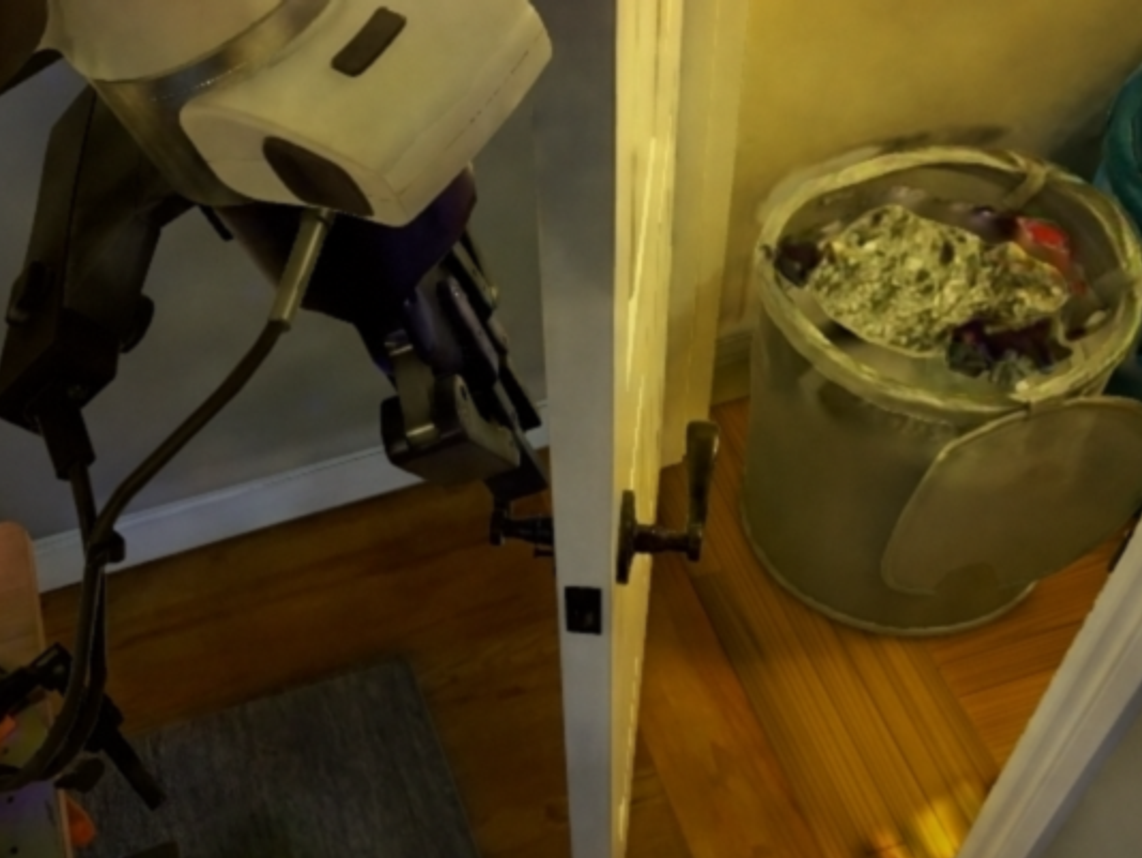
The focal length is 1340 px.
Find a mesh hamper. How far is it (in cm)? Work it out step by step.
Pixel: (954, 550)
Edges: (953, 145), (953, 632)
Apparent span = 632 - 145 = 487 px
Real span ≈ 64.6 cm
Distance from the camera = focal length * real span / apparent span = 1340 * 64.6 / 487 = 177.7 cm
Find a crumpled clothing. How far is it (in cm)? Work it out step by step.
Pixel: (914, 264)
Edges: (897, 350), (938, 222)
Apparent span = sqrt((938 - 897)^2 + (350 - 222)^2) = 134 px
Real span ≈ 16.8 cm
Distance from the camera = focal length * real span / apparent span = 1340 * 16.8 / 134 = 168.0 cm
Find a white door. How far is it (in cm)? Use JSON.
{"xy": [612, 491], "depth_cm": 77.1}
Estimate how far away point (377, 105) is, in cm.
32.2
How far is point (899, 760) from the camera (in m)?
1.741
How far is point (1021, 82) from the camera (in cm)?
178.4
